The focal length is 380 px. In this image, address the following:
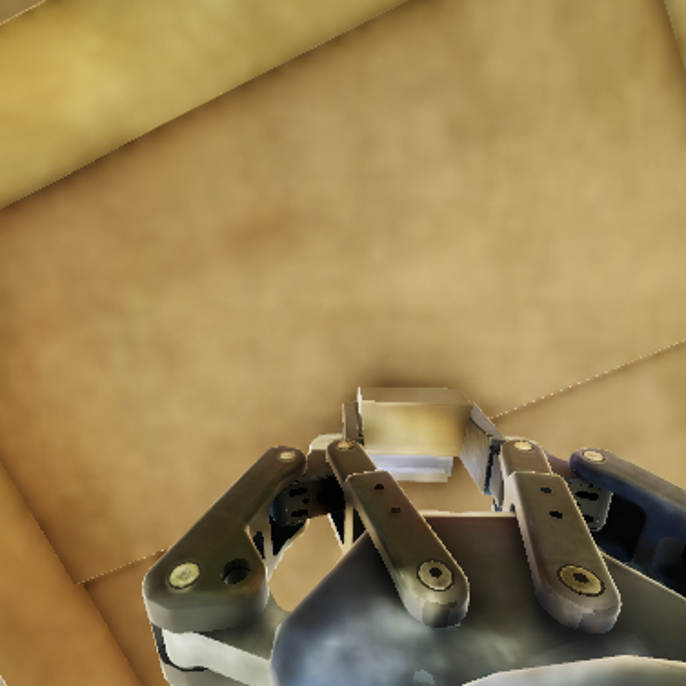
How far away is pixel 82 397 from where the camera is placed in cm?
17.5

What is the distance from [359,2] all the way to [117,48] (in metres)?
0.09

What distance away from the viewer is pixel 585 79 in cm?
17.6

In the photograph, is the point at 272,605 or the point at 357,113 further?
the point at 357,113

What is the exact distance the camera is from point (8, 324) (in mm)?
173

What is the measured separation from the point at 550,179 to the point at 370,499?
161 millimetres

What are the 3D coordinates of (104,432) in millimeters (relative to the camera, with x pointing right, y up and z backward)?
(-116, -45, -175)

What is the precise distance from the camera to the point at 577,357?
6.98 inches

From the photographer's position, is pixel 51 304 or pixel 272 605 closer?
pixel 272 605

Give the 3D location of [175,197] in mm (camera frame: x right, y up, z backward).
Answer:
(-75, 63, -174)

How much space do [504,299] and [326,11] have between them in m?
0.13

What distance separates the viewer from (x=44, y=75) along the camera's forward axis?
12.6 centimetres

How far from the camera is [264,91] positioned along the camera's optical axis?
0.570 ft

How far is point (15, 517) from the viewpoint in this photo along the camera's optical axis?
16.7 cm

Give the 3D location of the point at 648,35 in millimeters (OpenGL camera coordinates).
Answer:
(123, 122, -176)

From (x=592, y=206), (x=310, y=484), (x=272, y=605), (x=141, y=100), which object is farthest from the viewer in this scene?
(x=592, y=206)

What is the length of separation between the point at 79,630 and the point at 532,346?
0.26 meters

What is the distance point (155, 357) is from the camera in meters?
0.17

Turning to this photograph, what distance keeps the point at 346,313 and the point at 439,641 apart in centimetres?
13.3

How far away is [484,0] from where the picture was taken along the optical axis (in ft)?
0.57

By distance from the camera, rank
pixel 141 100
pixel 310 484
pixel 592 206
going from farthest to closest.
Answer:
pixel 592 206, pixel 141 100, pixel 310 484

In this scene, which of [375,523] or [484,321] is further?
[484,321]

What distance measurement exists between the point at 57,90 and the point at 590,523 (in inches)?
8.56
